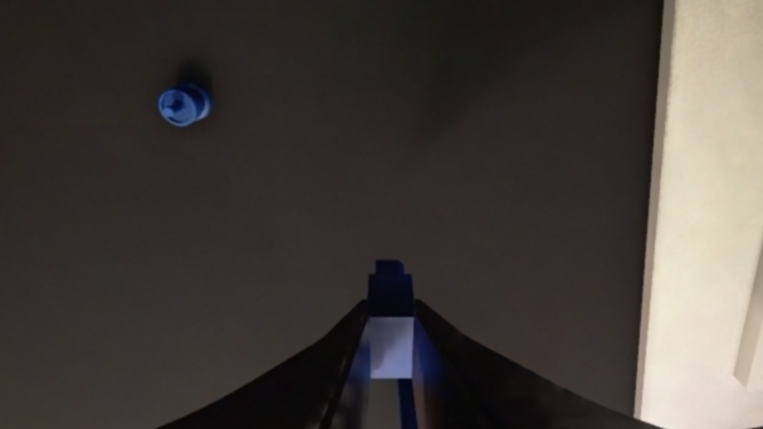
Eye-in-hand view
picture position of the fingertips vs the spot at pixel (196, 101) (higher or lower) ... lower
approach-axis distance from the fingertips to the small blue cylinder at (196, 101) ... 2.7 inches
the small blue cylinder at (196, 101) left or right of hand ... left
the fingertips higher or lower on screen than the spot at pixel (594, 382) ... higher
